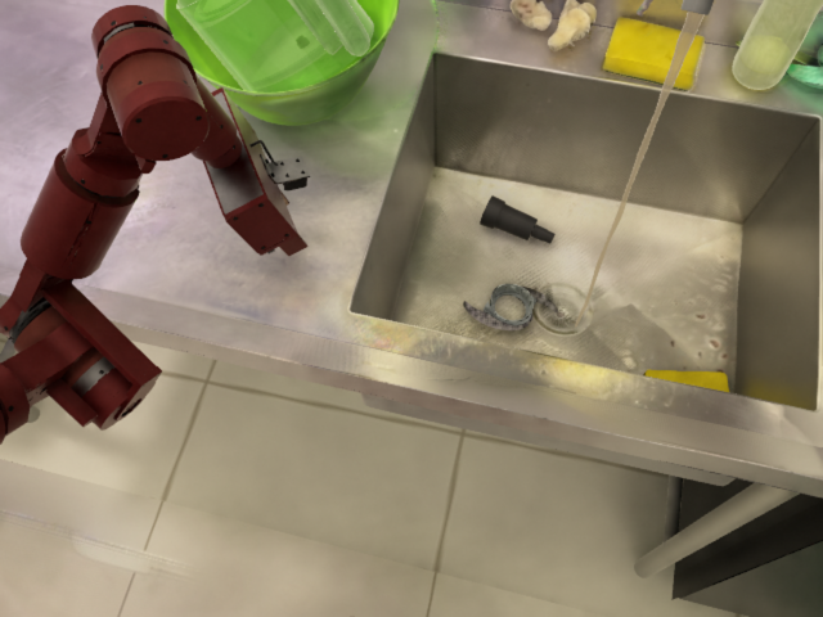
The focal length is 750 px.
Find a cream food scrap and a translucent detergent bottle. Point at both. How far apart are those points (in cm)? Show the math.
Cream food scrap: at (538, 19), depth ≈ 99.4 cm
Translucent detergent bottle: at (774, 22), depth ≈ 87.4 cm
Offset across the image ≈ 26.0 cm
Depth offset = 99.4 - 87.4 = 12.0 cm
Straight-line distance = √(offset across the image² + depth offset²) = √(26.0² + 12.0²) = 28.6 cm
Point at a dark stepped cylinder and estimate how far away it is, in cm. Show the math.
Location: (502, 214)
Edge pixels: (484, 209), (551, 242)
Size in the image = √((551 - 484)² + (242 - 209)²) = 75 px
Physical size ≈ 11.3 cm
Depth = focal length × physical size / size in the image = 750 × 11.3 / 75 = 113.0 cm
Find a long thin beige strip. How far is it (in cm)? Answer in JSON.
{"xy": [689, 25], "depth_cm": 61.3}
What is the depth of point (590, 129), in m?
1.063
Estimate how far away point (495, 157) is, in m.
1.164
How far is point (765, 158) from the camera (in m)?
1.030
